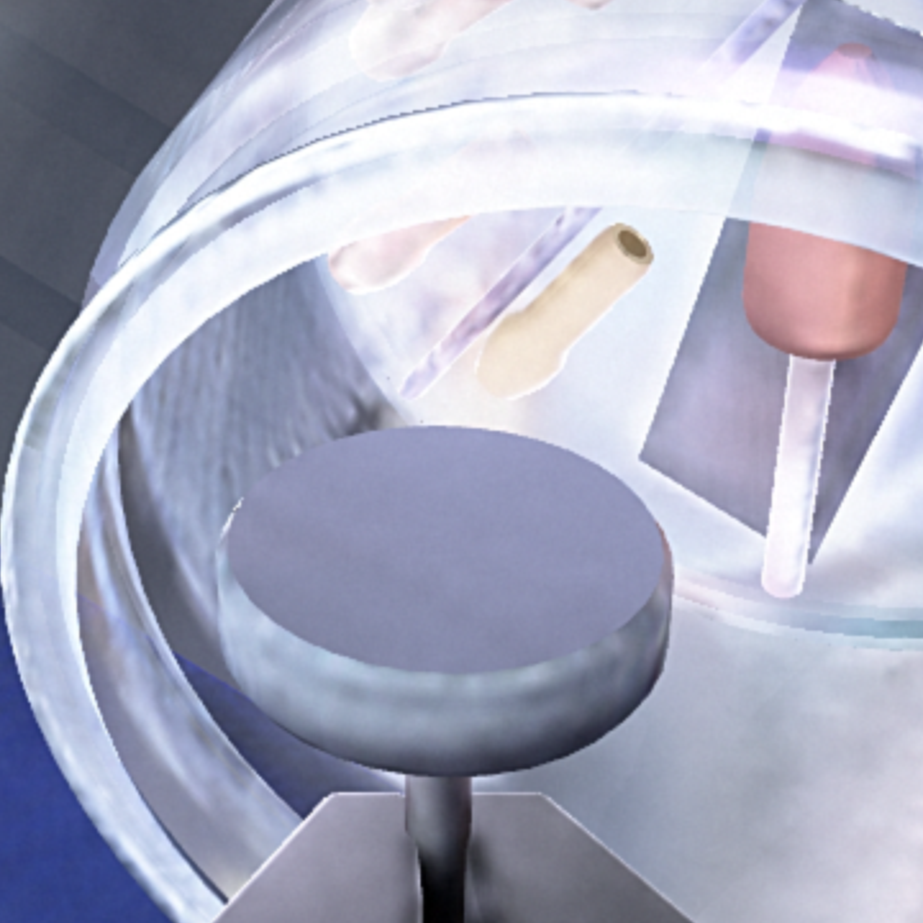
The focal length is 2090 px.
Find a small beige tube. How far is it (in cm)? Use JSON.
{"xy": [603, 275], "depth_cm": 13.8}
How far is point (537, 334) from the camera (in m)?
0.142
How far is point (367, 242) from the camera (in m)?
0.142
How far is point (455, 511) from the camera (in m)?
0.089
